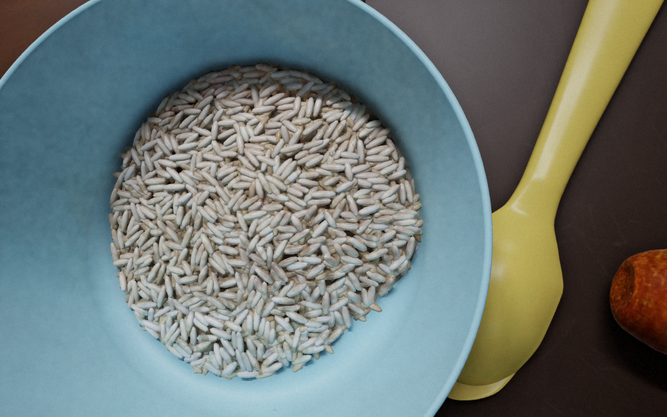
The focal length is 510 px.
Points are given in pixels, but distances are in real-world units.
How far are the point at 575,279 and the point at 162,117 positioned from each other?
0.126 metres

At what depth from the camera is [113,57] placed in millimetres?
131

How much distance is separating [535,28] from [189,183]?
0.112m

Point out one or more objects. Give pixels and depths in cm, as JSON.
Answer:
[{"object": "white rice", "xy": [234, 256], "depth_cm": 14.3}]

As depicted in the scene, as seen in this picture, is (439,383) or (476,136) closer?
(439,383)

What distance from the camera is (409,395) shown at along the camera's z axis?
110mm

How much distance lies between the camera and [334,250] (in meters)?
0.137

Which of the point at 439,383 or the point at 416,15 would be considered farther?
the point at 416,15

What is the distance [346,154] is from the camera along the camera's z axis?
13.4cm

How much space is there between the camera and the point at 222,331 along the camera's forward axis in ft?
0.474

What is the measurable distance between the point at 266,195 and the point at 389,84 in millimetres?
43

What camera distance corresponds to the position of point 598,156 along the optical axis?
0.148 meters

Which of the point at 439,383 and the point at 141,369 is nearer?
the point at 439,383

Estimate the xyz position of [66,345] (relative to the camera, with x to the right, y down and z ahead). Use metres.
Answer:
(-0.069, 0.035, 0.133)

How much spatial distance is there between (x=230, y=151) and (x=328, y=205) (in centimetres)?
3.1

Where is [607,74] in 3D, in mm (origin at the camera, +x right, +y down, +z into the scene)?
(78, -38, 146)

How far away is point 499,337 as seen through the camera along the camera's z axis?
13.5cm

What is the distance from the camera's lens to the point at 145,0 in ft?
0.395
